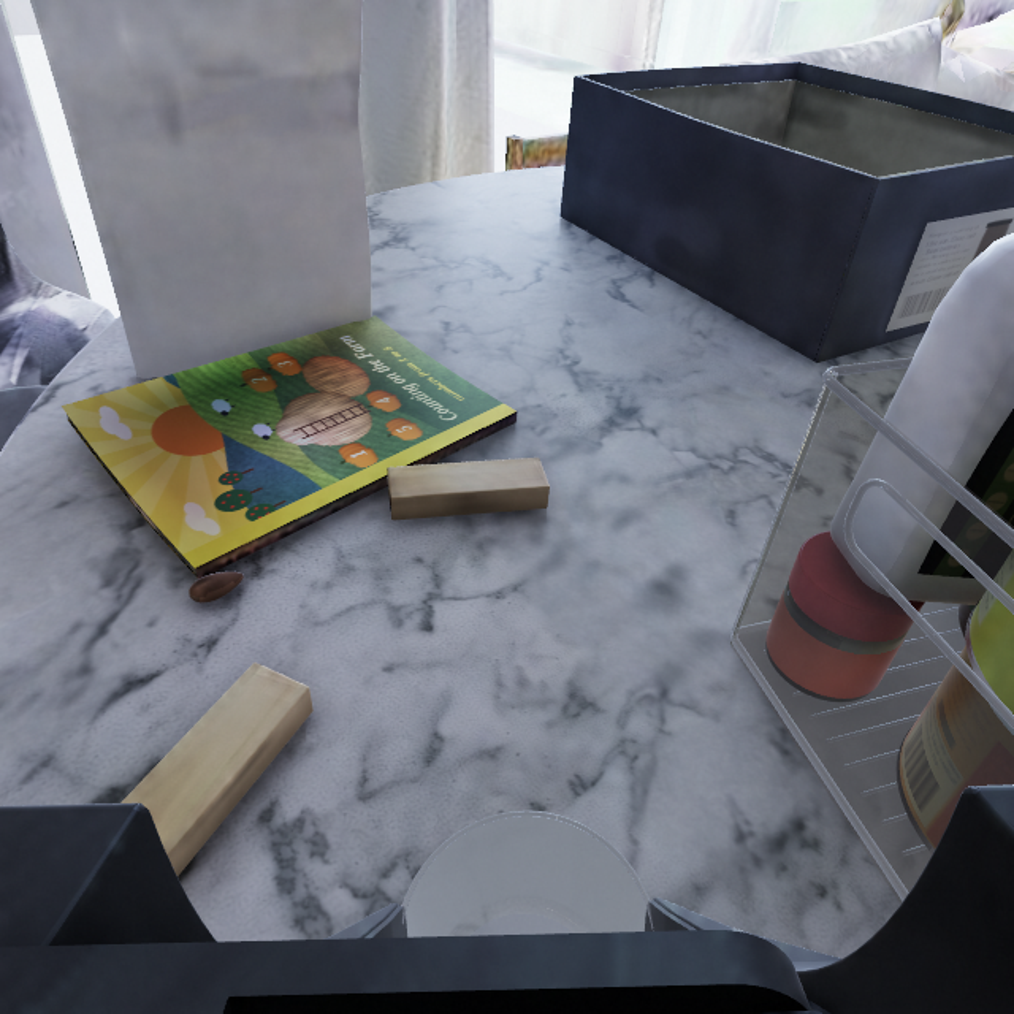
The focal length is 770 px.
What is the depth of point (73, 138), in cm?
36.1
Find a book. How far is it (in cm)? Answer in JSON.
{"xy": [197, 449], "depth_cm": 37.7}
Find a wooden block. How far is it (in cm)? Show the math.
Pixel: (431, 495)
Edge pixels: (388, 493), (547, 483)
Span in pixels = sqrt((547 - 388)^2 + (493 - 483)^2) = 159 px
Physical span: about 7.6 cm
Depth = focal length * physical span / span in pixels = 770 * 7.6 / 159 = 36.8 cm
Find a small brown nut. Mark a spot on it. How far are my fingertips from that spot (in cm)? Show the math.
Where the fingertips would meet: pixel (519, 921), depth: about 14.9 cm
Small brown nut: pixel (209, 588), depth: about 31.4 cm
Ahead = object depth - fingertip depth = 31.4 - 14.9 = 16.5 cm
Right of the fingertips: about -12.4 cm
Down from the fingertips: about -4.7 cm
Total distance = sqrt(ahead^2 + right^2 + down^2) = sqrt(16.5^2 + (-12.4)^2 + (-4.7)^2) = 21.2 cm
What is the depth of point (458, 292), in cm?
56.6
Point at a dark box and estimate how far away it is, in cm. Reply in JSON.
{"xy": [800, 219], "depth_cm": 48.5}
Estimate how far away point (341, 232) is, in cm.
44.3
